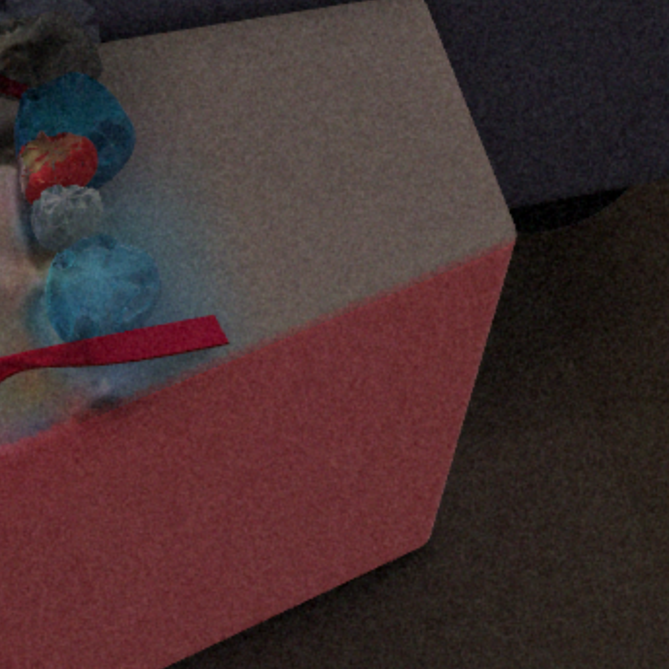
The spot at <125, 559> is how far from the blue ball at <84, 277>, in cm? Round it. 18 cm
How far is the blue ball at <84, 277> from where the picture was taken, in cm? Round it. 56 cm
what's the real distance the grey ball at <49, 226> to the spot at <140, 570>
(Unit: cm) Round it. 22 cm
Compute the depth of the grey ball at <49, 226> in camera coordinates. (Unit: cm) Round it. 56 cm
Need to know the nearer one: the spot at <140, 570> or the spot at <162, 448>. the spot at <162, 448>
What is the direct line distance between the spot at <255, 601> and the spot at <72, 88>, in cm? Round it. 35 cm
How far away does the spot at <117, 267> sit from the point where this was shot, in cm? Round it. 56 cm
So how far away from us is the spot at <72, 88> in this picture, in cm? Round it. 61 cm
